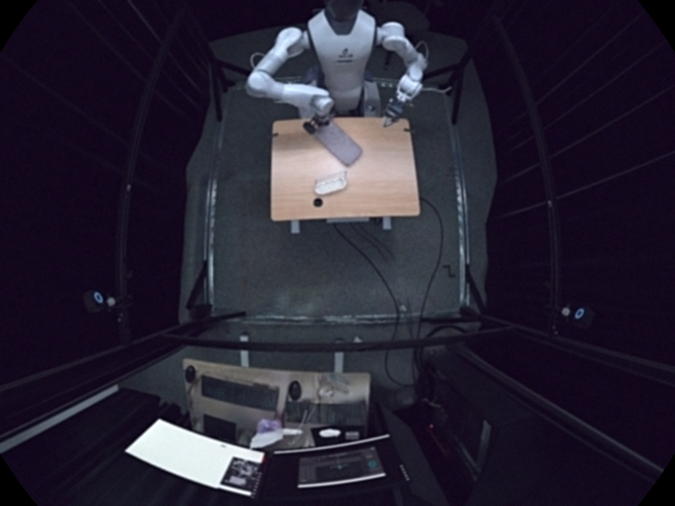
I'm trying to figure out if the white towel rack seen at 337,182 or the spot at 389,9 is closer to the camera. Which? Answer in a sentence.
Comparing how far the white towel rack seen at 337,182 and the spot at 389,9 are from the camera, the nearer is the white towel rack seen at 337,182.
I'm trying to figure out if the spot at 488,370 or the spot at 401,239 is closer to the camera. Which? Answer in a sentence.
Comparing how far the spot at 488,370 and the spot at 401,239 are from the camera, the nearer is the spot at 488,370.
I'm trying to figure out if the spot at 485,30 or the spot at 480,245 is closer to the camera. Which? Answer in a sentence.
Comparing how far the spot at 485,30 and the spot at 480,245 are from the camera, the nearer is the spot at 485,30.
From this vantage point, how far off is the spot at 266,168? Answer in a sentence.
The spot at 266,168 appears at a camera distance of 205 cm.
